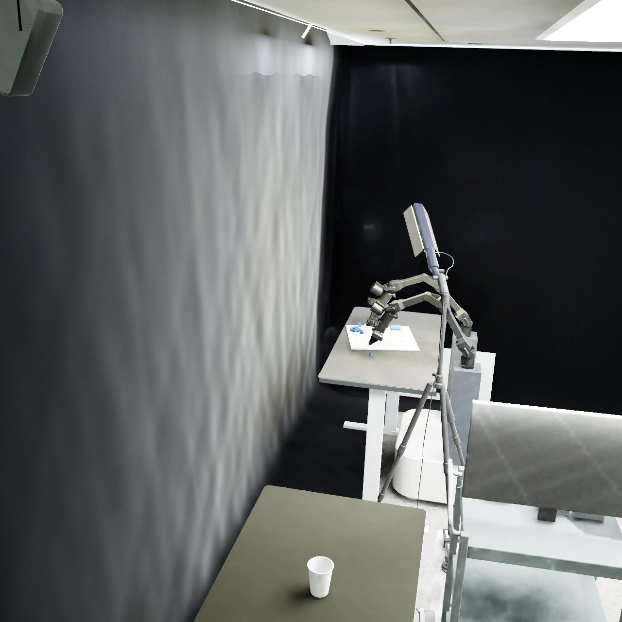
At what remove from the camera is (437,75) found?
4649 millimetres

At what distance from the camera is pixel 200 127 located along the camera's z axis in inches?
101.26

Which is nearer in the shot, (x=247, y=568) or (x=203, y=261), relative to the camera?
(x=247, y=568)

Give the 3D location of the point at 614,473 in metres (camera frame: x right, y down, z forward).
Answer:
(1.010, 0.538, 2.324)

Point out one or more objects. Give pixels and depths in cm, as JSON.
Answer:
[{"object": "light stand", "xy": [417, 214], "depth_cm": 354.5}, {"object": "cup", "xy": [315, 567], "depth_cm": 208.8}]

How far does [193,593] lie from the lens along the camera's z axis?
3.04m

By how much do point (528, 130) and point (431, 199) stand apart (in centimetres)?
77.6

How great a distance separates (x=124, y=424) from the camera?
2220 mm

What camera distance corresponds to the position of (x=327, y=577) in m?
2.03

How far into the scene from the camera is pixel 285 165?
3.86 metres

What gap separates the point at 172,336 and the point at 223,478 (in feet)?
3.43

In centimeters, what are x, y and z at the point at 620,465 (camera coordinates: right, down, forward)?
(102.4, 51.2, 231.2)

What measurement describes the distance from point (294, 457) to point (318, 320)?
1.21m

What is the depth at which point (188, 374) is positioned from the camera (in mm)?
2728

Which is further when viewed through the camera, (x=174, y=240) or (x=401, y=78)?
(x=401, y=78)

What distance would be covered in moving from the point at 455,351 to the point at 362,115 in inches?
70.88

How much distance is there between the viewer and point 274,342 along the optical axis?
403.4cm

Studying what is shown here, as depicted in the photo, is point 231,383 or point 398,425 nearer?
point 231,383
